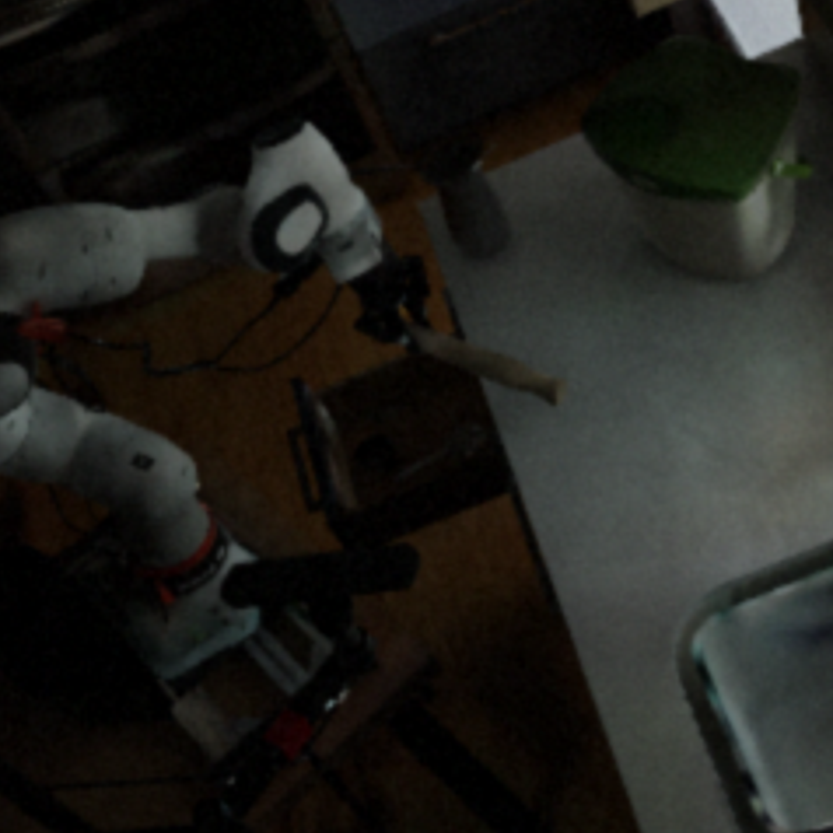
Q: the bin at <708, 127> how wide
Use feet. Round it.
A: Around 1 ft.
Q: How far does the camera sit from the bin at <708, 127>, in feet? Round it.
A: Around 6 ft.
